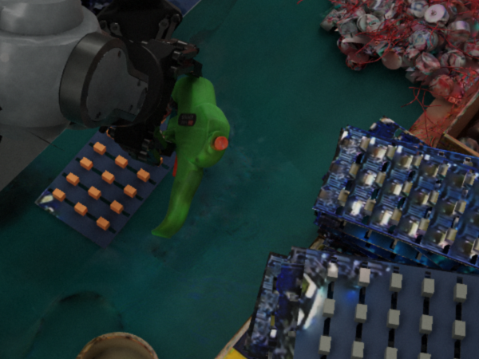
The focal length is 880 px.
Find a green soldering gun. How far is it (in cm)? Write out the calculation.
Position in the image: (194, 132)
Opposite edges: (188, 213), (198, 78)
Size in pixels = √((198 - 188)² + (213 - 78)²) = 135 px
Physical size ≈ 12.6 cm
Distance from the camera = focal length · physical size / size in pixels = 880 · 12.6 / 135 = 82.1 cm
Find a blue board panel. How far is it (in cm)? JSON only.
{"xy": [450, 203], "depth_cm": 78.0}
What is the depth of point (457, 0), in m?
0.99
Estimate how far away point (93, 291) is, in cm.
90.5
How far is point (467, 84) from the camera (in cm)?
97.8
